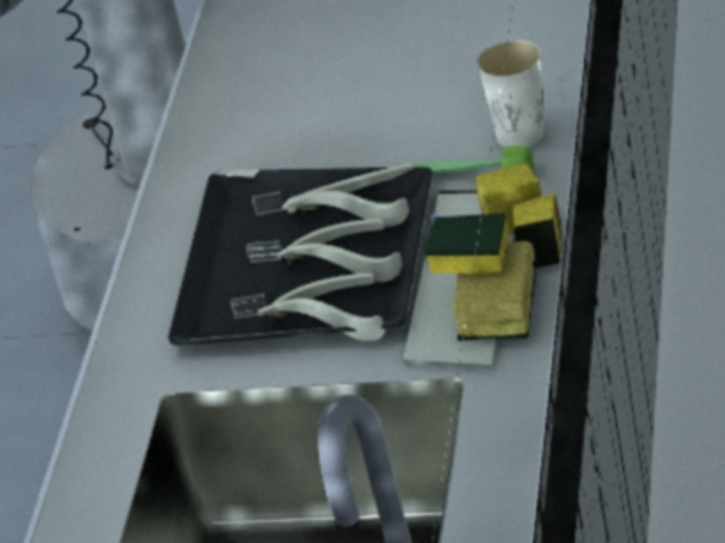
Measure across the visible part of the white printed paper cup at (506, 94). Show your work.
Real size ≈ 7.5 cm
Edges: (486, 95), (543, 93)
Size in the image = √((543 − 486)² + (95 − 93)²) = 57 px
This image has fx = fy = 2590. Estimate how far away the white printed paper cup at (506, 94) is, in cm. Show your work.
Depth = focal length × real size ÷ size in the image = 2590 × 7.5 ÷ 57 = 340.8 cm
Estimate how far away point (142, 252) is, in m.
3.435
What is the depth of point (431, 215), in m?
3.353
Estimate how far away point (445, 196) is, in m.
3.389
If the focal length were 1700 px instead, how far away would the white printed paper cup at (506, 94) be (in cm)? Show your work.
Depth = focal length × real size ÷ size in the image = 1700 × 7.5 ÷ 57 = 223.7 cm
